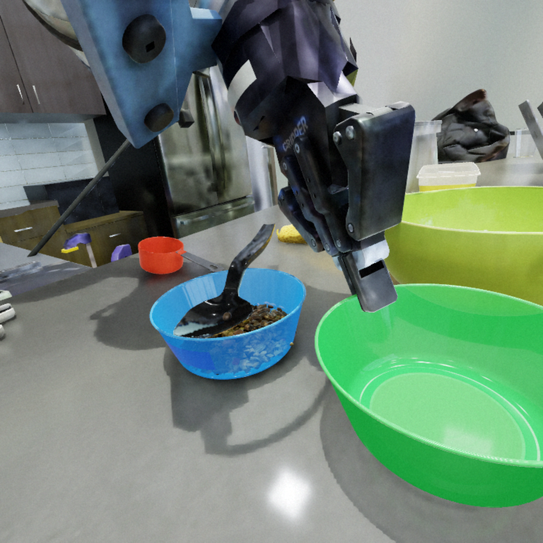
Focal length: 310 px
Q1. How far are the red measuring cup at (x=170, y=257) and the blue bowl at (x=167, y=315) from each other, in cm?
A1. 19.0

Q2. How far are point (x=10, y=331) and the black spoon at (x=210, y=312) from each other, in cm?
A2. 23.3

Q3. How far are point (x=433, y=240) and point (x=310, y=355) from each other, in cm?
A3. 12.1

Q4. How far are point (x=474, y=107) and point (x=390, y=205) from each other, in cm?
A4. 165.6

